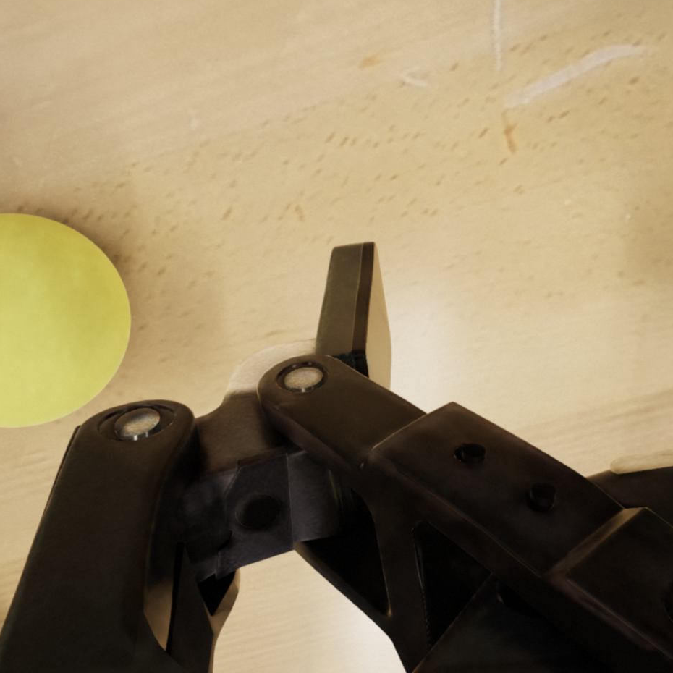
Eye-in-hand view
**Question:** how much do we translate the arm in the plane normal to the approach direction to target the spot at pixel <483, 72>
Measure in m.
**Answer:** 0.015 meters to the left, 0.006 meters up

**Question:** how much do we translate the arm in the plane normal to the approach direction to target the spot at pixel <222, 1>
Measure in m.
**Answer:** 0.084 meters to the left, 0.025 meters up

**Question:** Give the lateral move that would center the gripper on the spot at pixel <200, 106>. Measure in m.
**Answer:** 0.094 meters to the left

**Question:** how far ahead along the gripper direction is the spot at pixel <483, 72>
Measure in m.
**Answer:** 0.101 meters

